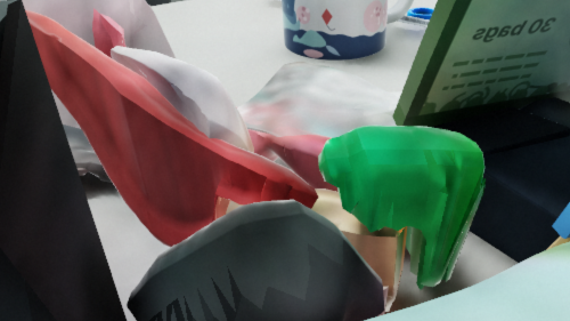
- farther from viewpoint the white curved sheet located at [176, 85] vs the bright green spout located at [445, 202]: white curved sheet
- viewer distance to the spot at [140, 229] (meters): 0.190
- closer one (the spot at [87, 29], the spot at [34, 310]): spot at [34, 310]
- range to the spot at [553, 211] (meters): 0.147
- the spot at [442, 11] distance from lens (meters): 0.145
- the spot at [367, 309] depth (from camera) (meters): 0.090
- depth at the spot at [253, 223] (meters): 0.090
